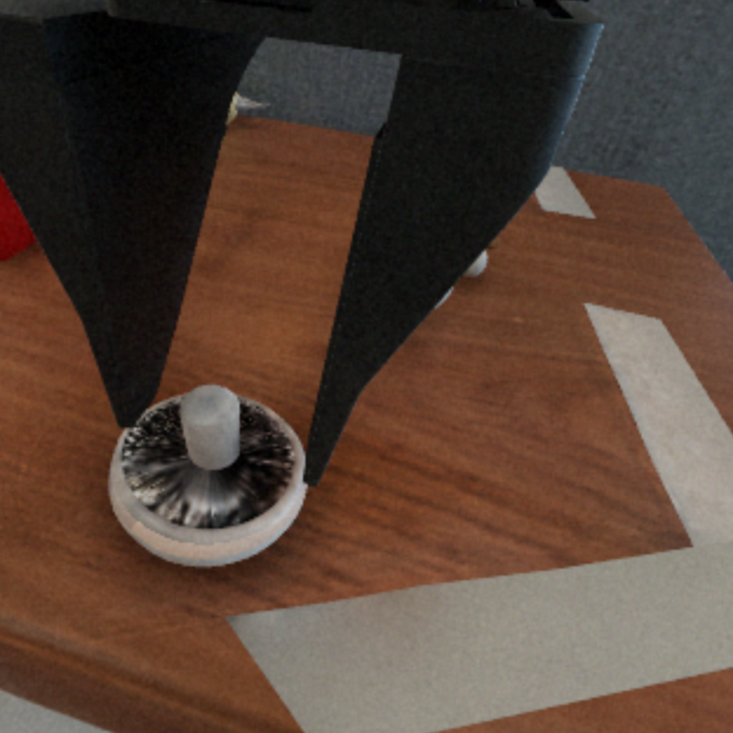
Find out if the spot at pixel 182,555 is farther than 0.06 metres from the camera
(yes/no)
Yes.
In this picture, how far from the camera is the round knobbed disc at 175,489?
0.122 metres.
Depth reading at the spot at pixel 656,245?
0.323 metres.
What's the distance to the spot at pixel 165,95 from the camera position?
0.097 metres.
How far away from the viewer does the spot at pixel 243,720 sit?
0.110 metres.
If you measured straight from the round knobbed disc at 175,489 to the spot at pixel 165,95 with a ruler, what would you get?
0.083 metres.
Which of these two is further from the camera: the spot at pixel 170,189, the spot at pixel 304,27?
The spot at pixel 170,189.
